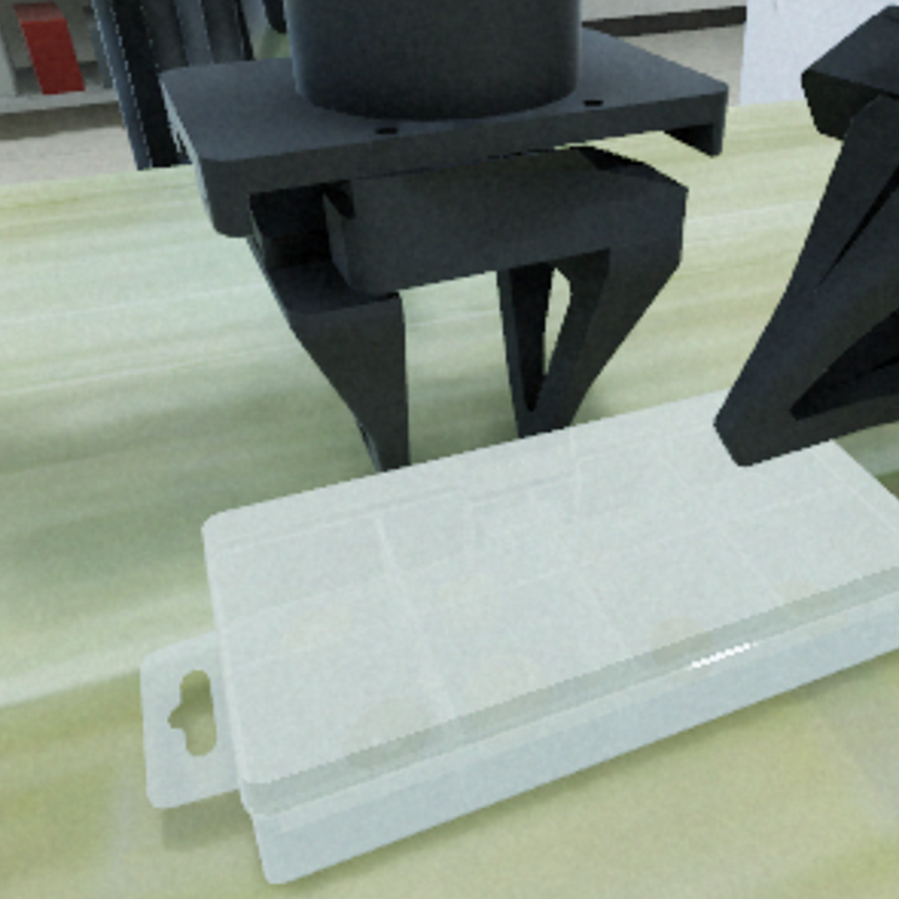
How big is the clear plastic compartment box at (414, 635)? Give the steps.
Real size: about 15.2 cm
Edge pixels: (143, 740), (859, 465)
Size in the image = sqrt((859 - 143)^2 + (740 - 465)^2) = 767 px
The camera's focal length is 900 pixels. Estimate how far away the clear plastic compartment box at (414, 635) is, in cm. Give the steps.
Distance = focal length * real size / size in the image = 900 * 15.2 / 767 = 17.8 cm
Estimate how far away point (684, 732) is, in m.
0.18
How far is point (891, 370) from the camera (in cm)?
20.3
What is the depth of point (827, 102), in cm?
21.5
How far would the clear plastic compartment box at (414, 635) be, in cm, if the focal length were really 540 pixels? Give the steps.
Distance = focal length * real size / size in the image = 540 * 15.2 / 767 = 10.7 cm
